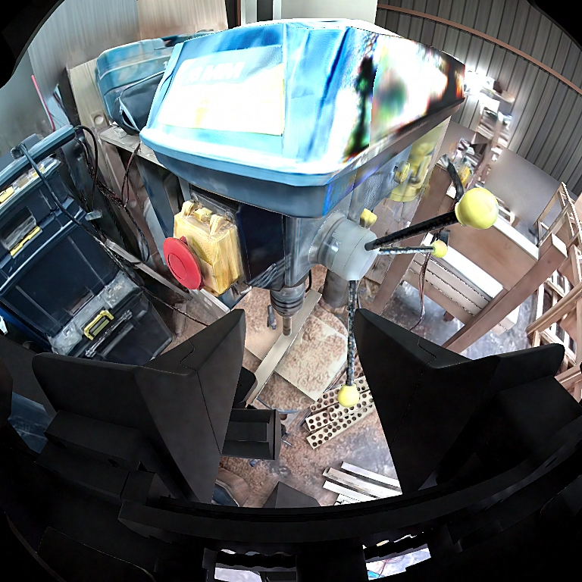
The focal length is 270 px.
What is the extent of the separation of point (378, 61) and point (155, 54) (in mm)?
795

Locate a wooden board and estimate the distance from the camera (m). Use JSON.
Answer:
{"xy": [320, 356], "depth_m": 0.517}

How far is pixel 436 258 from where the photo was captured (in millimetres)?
645

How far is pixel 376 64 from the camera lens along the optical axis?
0.313 feet

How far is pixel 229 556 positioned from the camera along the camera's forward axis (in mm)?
35

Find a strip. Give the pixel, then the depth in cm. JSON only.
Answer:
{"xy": [377, 489], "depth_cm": 69.0}

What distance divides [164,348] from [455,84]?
45.70 inches

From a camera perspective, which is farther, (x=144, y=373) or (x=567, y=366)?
(x=567, y=366)

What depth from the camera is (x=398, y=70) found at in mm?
116

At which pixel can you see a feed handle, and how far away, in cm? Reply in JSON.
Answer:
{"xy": [478, 202], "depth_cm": 12.0}

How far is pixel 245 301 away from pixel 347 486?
719 millimetres

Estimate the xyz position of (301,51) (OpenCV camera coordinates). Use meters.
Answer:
(0.005, -0.106, 0.085)

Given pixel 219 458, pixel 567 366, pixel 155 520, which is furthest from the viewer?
pixel 567 366

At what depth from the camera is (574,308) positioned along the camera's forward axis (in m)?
0.764

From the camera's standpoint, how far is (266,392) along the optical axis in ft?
1.635

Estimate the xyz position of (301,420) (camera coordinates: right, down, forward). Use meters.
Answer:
(0.036, 0.429, 0.819)

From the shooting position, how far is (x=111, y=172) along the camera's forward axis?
766 mm

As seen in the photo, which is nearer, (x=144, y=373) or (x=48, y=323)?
(x=144, y=373)

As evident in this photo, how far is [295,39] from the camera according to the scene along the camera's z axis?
8.4 cm

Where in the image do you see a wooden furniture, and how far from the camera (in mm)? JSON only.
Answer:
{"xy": [524, 270], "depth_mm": 415}

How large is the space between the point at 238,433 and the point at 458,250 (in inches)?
22.56
